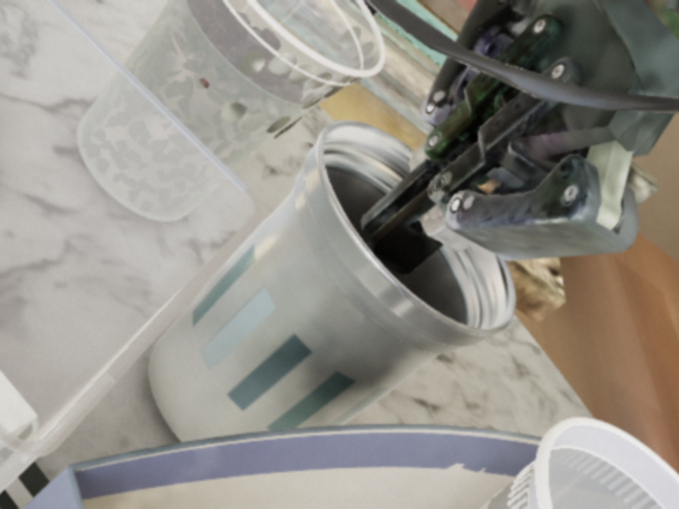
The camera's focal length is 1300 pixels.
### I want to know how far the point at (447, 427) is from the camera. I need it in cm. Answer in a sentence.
The depth is 41.1 centimetres.

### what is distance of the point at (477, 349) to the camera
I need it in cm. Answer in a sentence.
It's roughly 72.4 centimetres from the lens.

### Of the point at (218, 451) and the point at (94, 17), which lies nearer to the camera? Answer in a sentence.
The point at (218, 451) is nearer the lens.

